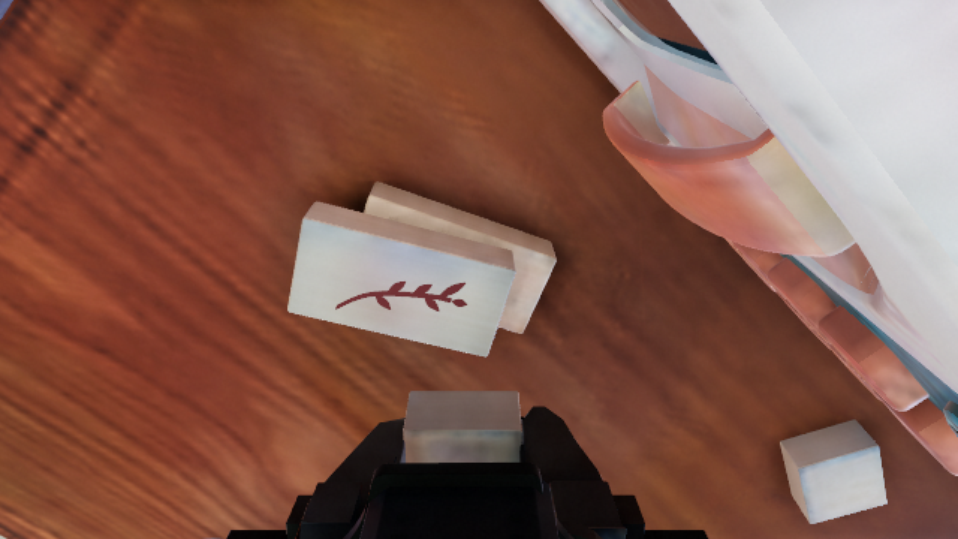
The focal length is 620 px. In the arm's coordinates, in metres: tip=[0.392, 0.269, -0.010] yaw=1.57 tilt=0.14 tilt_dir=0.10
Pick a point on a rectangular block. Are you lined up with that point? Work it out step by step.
Rectangular block: pixel (533, 256)
Spot straight below the gripper: (465, 332)
Gap right in the image ≈ 0.021 m
Gap up in the image ≈ 0.036 m
Image right, in the arm's axes = (cos(yaw), sin(yaw)) = (cos(1.57), sin(1.57)) = (0.001, 1.000)
Image up, in the arm's axes = (-sin(yaw), cos(yaw)) = (-1.000, 0.001)
Move = gap right × image right + gap up × image up = 0.021 × (0.001, 1.000) + 0.036 × (-1.000, 0.001) = (-0.036, 0.021) m
Target = tip + move = (0.392, 0.269) + (-0.036, 0.021) = (0.356, 0.290) m
Length of the move = √((-0.036)² + 0.021²) = 0.042 m
Lined up (within 0.02 m)? 0.042 ≥ 0.02, so no
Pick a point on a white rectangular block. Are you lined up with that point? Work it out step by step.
White rectangular block: pixel (395, 277)
Spot straight below the gripper: (465, 332)
Gap right in the image ≈ -0.020 m
Gap up in the image ≈ 0.036 m
Image right, in the arm's axes = (cos(yaw), sin(yaw)) = (cos(1.57), sin(1.57)) = (0.001, 1.000)
Image up, in the arm's axes = (-sin(yaw), cos(yaw)) = (-1.000, 0.001)
Move = gap right × image right + gap up × image up = -0.020 × (0.001, 1.000) + 0.036 × (-1.000, 0.001) = (-0.036, -0.020) m
Target = tip + move = (0.392, 0.269) + (-0.036, -0.020) = (0.356, 0.249) m
Length of the move = √((-0.036)² + (-0.020)²) = 0.041 m
Lined up (within 0.02 m)? 0.041 ≥ 0.02, so no
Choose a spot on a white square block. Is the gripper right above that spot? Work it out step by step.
White square block: pixel (834, 452)
Spot straight below the gripper: (465, 332)
Gap right in the image ≈ 0.136 m
Gap up in the image ≈ -0.044 m
Image right, in the arm's axes = (cos(yaw), sin(yaw)) = (cos(1.57), sin(1.57)) = (0.001, 1.000)
Image up, in the arm's axes = (-sin(yaw), cos(yaw)) = (-1.000, 0.001)
Move = gap right × image right + gap up × image up = 0.136 × (0.001, 1.000) + (-0.044) × (-1.000, 0.001) = (0.044, 0.136) m
Target = tip + move = (0.392, 0.269) + (0.044, 0.136) = (0.436, 0.405) m
Length of the move = √(0.044² + 0.136²) = 0.143 m
Lined up (within 0.02 m)? 0.143 ≥ 0.02, so no
